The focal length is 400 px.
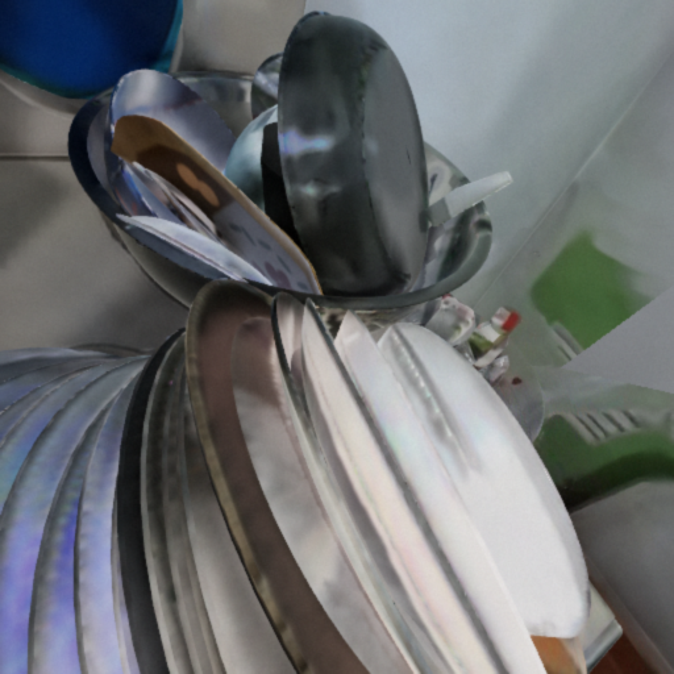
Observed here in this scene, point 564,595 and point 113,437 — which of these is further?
point 564,595

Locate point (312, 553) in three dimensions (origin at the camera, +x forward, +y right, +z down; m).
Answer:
(0.111, -0.007, 0.060)

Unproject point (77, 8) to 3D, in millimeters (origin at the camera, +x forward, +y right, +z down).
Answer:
(329, -212, -268)

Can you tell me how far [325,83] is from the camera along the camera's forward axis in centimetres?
25.0

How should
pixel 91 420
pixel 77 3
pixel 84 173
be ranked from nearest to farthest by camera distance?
1. pixel 91 420
2. pixel 84 173
3. pixel 77 3

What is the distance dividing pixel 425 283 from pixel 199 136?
0.270 metres

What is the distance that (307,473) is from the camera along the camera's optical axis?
133 mm

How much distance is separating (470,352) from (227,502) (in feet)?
1.610

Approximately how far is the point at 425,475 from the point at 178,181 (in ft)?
0.851

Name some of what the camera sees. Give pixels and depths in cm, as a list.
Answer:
- plate (328, 650): 9.1 cm
- dark grey pan (324, 98): 24.9 cm

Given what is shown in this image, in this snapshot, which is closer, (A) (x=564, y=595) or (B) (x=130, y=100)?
(A) (x=564, y=595)

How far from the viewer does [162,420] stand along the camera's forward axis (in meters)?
0.114

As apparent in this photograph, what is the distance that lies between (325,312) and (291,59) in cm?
16.1

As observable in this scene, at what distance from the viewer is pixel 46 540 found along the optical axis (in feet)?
0.335

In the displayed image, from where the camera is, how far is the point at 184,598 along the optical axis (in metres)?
0.087

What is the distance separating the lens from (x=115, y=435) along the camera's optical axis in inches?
4.84

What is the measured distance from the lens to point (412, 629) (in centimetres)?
13.4

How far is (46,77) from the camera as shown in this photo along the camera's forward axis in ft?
1.153
